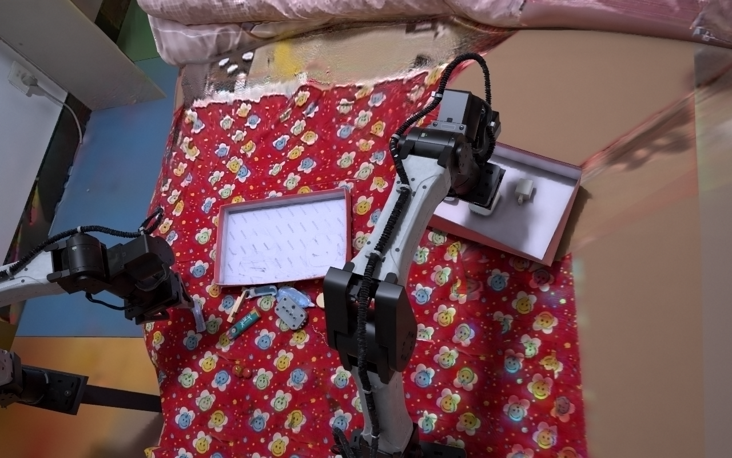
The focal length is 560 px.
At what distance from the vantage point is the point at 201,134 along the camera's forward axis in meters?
1.36

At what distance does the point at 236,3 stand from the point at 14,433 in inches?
59.61

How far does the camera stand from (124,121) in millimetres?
2247

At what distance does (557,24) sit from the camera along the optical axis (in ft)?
3.84

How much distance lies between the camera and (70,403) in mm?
1160

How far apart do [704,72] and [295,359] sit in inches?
36.75

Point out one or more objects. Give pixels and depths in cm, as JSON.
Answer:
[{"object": "teal lighter", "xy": [250, 319], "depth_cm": 110.7}, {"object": "white charger plug", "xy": [520, 193], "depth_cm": 99.4}, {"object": "light blue correction tape", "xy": [299, 298], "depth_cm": 108.6}]

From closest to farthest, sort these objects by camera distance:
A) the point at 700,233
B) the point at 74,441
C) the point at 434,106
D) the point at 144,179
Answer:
1. the point at 434,106
2. the point at 700,233
3. the point at 74,441
4. the point at 144,179

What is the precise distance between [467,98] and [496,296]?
0.39 m

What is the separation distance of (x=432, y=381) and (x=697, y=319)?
1.435 ft

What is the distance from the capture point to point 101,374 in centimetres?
176.4

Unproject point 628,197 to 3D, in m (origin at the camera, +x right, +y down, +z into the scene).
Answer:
(0.463, -0.056, 0.980)

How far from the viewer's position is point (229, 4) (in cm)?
134.6

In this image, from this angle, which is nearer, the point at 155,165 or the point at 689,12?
the point at 689,12

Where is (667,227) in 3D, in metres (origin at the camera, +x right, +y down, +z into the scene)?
(0.509, -0.002, 0.937)

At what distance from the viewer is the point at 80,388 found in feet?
3.86

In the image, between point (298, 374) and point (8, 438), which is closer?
point (298, 374)

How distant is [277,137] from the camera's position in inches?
50.02
